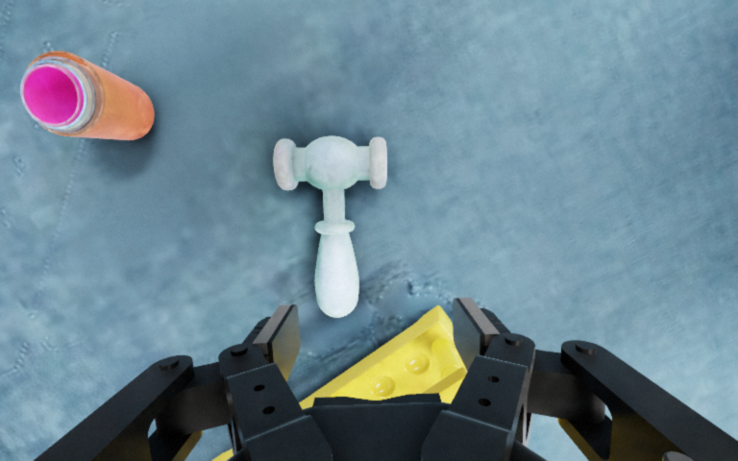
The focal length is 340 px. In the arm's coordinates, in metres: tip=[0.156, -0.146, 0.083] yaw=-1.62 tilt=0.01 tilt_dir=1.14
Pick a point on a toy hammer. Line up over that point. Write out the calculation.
Toy hammer: at (340, 168)
Going straight down, the gripper lands at: (375, 259)
Error right in the picture ≈ -0.019 m
Error up in the picture ≈ 0.068 m
Picture right, in the arm's axes = (cos(yaw), sin(yaw)) = (cos(-1.62), sin(-1.62)) = (-0.049, -0.999)
Picture up, in the arm's axes = (-sin(yaw), cos(yaw)) = (0.999, -0.049)
Move = error right × picture right + error up × picture up = -0.019 × (-0.049, -0.999) + 0.068 × (0.999, -0.049) = (0.069, 0.016) m
Target = tip + move = (0.156, -0.146) + (0.069, 0.016) = (0.225, -0.130) m
Distance to move = √(0.069² + 0.016²) = 0.071 m
Lined up already (within 0.02 m)? 0.071 ≥ 0.02, so no
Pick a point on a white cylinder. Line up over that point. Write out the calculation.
White cylinder: at (82, 117)
Going straight down, the gripper lands at: (375, 259)
Error right in the picture ≈ -0.157 m
Error up in the picture ≈ 0.101 m
Picture right, in the arm's axes = (cos(yaw), sin(yaw)) = (cos(-1.62), sin(-1.62)) = (-0.049, -0.999)
Picture up, in the arm's axes = (-sin(yaw), cos(yaw)) = (0.999, -0.049)
Move = error right × picture right + error up × picture up = -0.157 × (-0.049, -0.999) + 0.101 × (0.999, -0.049) = (0.109, 0.152) m
Target = tip + move = (0.156, -0.146) + (0.109, 0.152) = (0.265, 0.006) m
Distance to move = √(0.109² + 0.152²) = 0.187 m
Lined up already (within 0.02 m)? 0.187 ≥ 0.02, so no
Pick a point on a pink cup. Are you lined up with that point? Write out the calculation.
Pink cup: at (53, 92)
Going straight down, the gripper lands at: (375, 259)
Error right in the picture ≈ -0.184 m
Error up in the picture ≈ 0.119 m
Picture right, in the arm's axes = (cos(yaw), sin(yaw)) = (cos(-1.62), sin(-1.62)) = (-0.049, -0.999)
Picture up, in the arm's axes = (-sin(yaw), cos(yaw)) = (0.999, -0.049)
Move = error right × picture right + error up × picture up = -0.184 × (-0.049, -0.999) + 0.119 × (0.999, -0.049) = (0.128, 0.178) m
Target = tip + move = (0.156, -0.146) + (0.128, 0.178) = (0.284, 0.032) m
Distance to move = √(0.128² + 0.178²) = 0.219 m
Lined up (within 0.02 m)? 0.219 ≥ 0.02, so no
